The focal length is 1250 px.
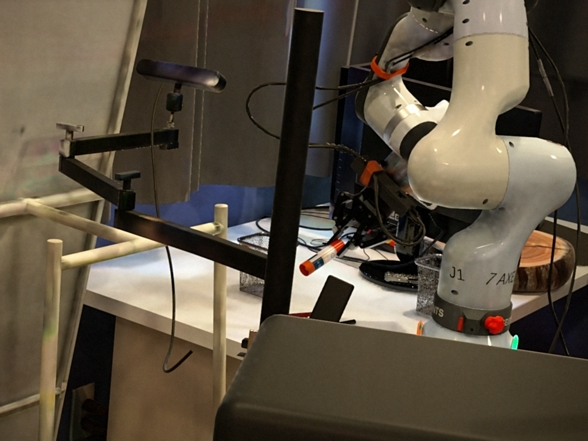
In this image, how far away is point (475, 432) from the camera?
1300 millimetres

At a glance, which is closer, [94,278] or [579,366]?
[579,366]

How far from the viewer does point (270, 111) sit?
2822 millimetres

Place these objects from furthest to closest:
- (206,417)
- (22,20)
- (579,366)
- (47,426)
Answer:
1. (206,417)
2. (22,20)
3. (47,426)
4. (579,366)

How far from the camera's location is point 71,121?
205.2 centimetres

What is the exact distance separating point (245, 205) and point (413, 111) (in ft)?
2.988

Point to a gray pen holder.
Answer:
[420,309]

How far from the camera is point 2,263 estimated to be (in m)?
2.052

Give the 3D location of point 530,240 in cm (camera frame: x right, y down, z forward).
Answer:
(54.7, 4.5, 289.1)

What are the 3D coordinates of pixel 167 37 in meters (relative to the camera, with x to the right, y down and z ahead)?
(-0.251, -0.363, 2.486)

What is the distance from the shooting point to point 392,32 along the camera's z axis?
2.180m

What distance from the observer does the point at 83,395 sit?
269.5cm

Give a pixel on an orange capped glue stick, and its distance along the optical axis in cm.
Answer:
(304, 267), 238.6 cm

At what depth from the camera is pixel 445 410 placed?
1350 millimetres

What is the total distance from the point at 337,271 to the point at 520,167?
100.9 centimetres

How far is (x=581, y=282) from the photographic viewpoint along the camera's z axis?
9.685 ft

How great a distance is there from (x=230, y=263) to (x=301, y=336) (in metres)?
0.186

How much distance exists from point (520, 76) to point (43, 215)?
771 mm

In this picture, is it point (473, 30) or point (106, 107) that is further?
point (106, 107)
